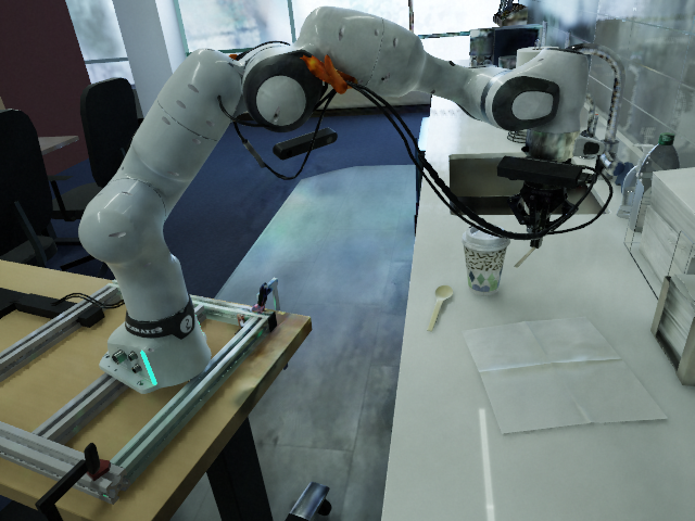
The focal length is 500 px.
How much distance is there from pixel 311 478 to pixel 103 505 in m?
0.98

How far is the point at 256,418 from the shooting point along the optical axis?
1933 mm

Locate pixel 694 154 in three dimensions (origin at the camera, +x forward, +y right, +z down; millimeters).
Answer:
(1096, 759, -232)

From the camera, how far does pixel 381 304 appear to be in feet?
8.39

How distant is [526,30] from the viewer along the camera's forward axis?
2469mm

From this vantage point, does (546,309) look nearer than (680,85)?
Yes

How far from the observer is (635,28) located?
4.723 ft

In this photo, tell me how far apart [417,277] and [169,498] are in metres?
0.62

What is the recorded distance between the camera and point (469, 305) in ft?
3.21

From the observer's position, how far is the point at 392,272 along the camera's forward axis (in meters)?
2.83

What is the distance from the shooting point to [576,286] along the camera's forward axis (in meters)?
1.01

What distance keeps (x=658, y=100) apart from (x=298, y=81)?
1063 mm

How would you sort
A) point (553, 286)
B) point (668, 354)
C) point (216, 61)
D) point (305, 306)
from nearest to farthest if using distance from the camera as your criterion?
point (216, 61) → point (668, 354) → point (553, 286) → point (305, 306)

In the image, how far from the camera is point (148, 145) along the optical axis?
75.3cm

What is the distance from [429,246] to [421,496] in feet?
2.23

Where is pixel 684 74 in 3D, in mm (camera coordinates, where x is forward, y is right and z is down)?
(1144, 770, -425)

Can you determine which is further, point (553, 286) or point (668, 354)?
point (553, 286)

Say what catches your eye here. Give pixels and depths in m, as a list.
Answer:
- tall tap spout [618,81]: 1.368 m
- metal napkin holder [682,372]: 0.746 m
- white paper towel [565,380]: 0.771 m
- paper coffee cup [479,281]: 0.984 m
